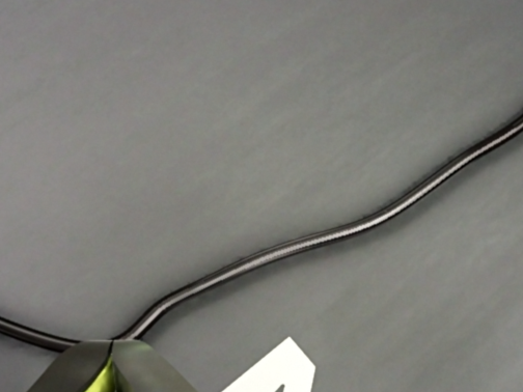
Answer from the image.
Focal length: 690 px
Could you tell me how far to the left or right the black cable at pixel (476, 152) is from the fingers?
Maybe 0.083 m to the right.
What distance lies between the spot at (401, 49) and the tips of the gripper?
It measures 0.149 m.
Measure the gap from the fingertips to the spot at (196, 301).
About 0.076 m straight-line.
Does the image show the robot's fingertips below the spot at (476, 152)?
Yes.
